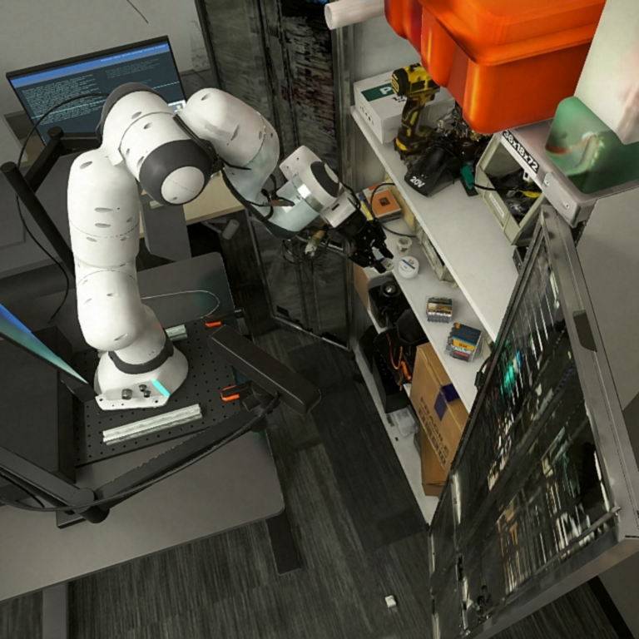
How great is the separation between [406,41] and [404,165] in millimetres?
345

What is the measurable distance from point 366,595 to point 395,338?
100.1cm

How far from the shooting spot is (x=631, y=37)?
0.53 metres

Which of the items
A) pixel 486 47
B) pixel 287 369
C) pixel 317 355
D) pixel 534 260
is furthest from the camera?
pixel 317 355

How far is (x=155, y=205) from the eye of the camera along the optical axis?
5.979ft

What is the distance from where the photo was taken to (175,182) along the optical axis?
79.6 cm

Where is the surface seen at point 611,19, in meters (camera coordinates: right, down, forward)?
(0.292, -0.299, 0.549)

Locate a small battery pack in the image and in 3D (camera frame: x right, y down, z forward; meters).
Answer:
(437,314), at (0.305, -0.014, 1.424)

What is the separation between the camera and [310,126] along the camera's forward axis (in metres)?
1.56

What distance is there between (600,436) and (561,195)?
0.30m

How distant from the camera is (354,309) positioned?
2.23 metres

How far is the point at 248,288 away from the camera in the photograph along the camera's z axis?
293.0 cm

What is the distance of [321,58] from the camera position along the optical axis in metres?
1.38

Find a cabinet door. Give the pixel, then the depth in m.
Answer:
(512,540), 0.867 m

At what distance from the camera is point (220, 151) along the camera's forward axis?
0.88m

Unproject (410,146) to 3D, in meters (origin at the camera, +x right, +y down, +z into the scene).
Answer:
(0.219, -0.417, 1.324)

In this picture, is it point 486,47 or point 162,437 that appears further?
point 162,437

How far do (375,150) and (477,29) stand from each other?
0.79 metres

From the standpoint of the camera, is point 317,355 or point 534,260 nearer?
point 534,260
